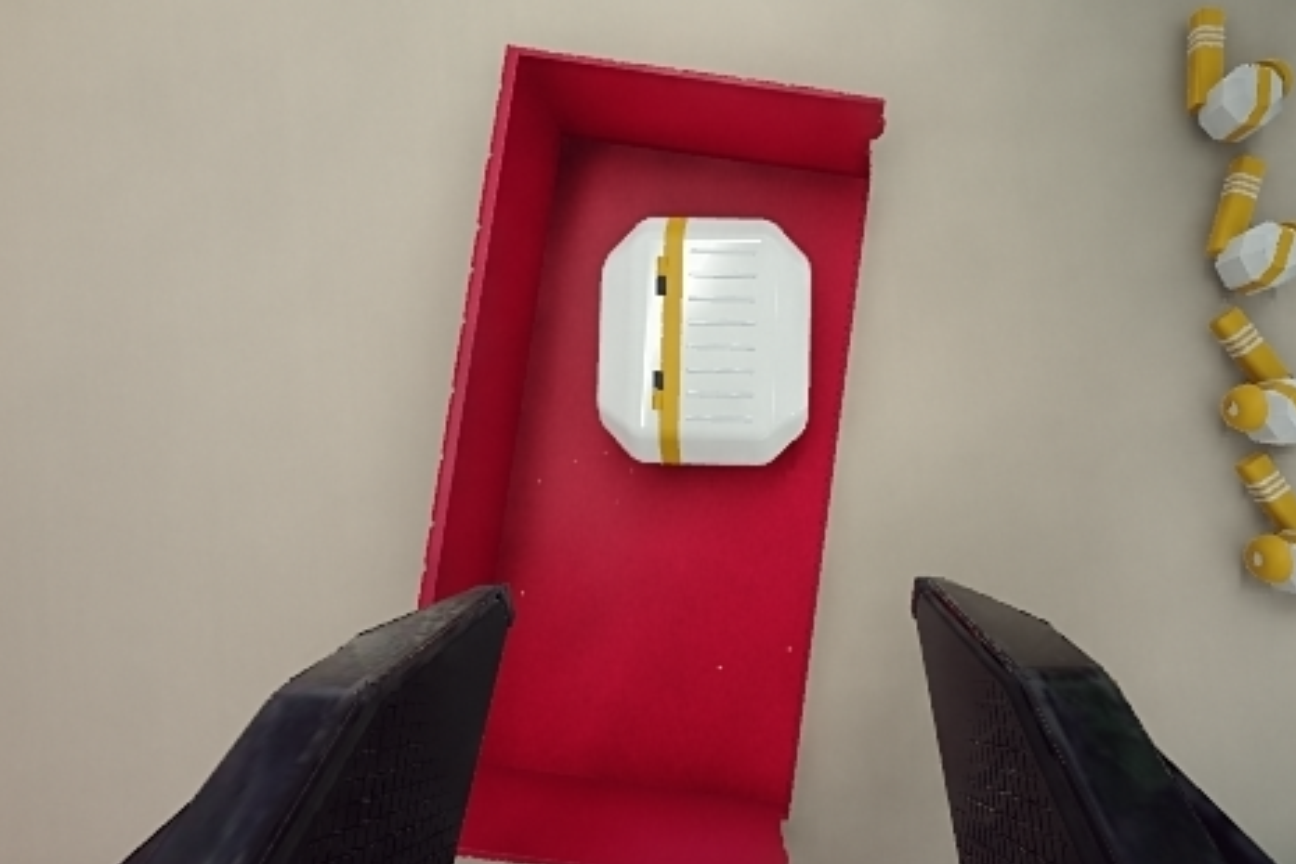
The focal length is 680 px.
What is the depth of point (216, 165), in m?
0.158
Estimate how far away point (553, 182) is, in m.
0.155
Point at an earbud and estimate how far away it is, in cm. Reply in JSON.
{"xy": [1291, 550], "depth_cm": 14.5}
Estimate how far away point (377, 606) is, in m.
0.153
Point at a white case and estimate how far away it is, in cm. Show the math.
Position in the image: (667, 374)
Opposite edges: (700, 462), (708, 218)
Span in the image = √((708 - 700)² + (462 - 218)²) = 244 px
Actual span ≈ 5.0 cm
Distance = focal length · actual span / span in the image = 680 · 5.0 / 244 = 13.9 cm
